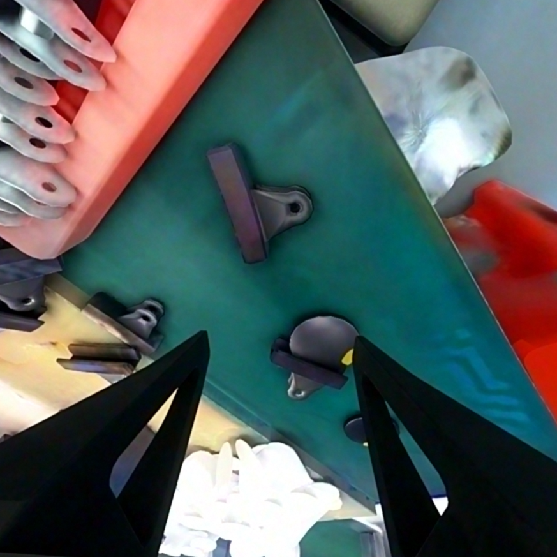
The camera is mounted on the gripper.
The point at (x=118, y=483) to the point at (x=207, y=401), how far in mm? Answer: around 106 mm
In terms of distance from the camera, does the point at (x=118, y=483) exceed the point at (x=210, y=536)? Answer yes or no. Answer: no
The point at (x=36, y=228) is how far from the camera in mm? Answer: around 127 mm
